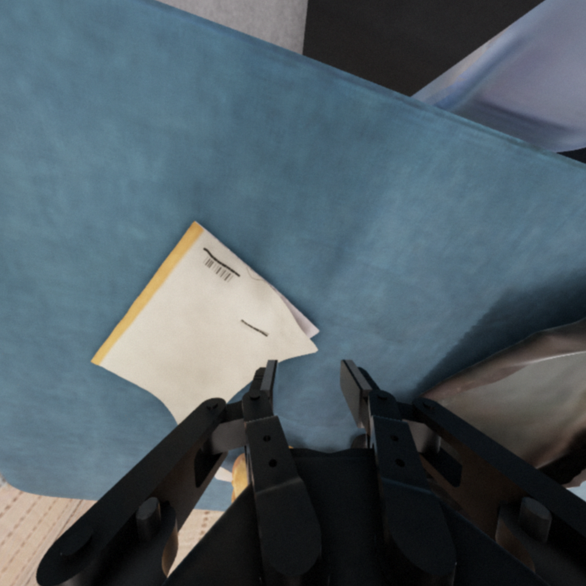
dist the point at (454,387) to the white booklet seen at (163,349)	314 mm
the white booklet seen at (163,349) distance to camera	213 mm
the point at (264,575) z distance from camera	40 mm
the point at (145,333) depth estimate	203 mm
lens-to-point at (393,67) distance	220 mm
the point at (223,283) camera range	180 mm
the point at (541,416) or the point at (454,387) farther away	the point at (541,416)
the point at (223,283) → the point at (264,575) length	164 mm
